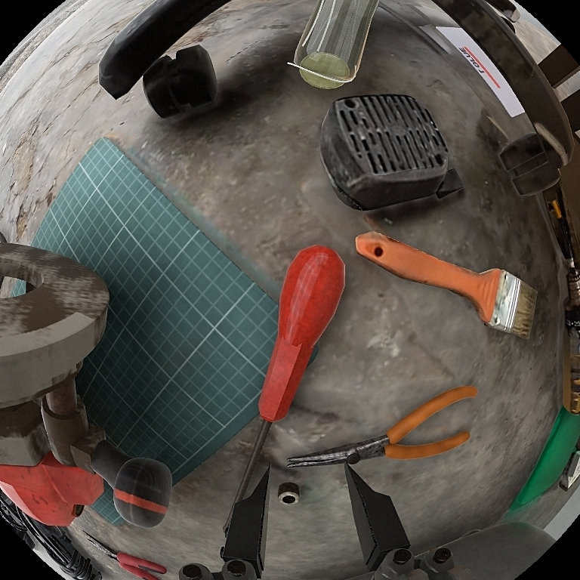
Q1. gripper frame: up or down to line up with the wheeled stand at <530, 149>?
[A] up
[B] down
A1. [A]

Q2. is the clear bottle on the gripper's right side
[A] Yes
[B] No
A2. [A]

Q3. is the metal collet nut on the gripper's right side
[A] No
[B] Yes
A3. [A]

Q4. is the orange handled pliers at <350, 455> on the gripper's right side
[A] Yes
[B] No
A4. [A]

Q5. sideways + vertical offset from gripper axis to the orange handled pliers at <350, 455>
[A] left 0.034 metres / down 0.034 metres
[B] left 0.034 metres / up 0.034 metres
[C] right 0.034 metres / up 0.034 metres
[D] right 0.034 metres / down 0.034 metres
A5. [D]

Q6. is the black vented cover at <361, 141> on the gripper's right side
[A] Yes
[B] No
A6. [A]

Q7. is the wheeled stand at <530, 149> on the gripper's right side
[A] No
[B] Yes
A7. [B]

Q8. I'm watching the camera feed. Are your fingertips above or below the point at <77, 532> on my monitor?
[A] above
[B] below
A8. [A]

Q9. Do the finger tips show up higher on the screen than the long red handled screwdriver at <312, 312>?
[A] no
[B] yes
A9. [A]

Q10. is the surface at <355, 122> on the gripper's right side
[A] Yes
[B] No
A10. [A]

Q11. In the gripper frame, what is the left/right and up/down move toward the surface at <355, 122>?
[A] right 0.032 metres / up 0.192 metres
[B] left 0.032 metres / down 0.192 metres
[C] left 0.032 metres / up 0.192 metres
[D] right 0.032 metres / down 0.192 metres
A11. [A]

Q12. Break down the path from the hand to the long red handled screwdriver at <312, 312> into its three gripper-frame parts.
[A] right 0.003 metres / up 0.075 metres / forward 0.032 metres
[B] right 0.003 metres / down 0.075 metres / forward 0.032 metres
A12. [A]

